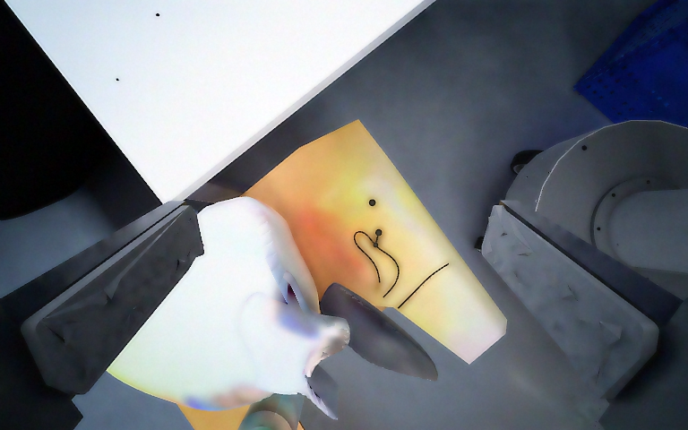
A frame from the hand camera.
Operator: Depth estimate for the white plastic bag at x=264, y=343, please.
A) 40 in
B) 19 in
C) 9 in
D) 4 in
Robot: C
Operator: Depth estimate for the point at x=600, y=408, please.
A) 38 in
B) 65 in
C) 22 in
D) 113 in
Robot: A
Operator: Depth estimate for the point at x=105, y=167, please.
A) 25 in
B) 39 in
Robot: B
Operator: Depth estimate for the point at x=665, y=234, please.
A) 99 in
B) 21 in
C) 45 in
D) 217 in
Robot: B
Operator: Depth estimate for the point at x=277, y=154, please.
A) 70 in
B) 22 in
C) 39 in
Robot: C
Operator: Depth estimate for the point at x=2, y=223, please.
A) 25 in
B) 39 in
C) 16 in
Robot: B
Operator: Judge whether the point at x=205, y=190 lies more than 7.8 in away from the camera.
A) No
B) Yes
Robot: B
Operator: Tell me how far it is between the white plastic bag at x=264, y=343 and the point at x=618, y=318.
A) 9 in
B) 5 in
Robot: A
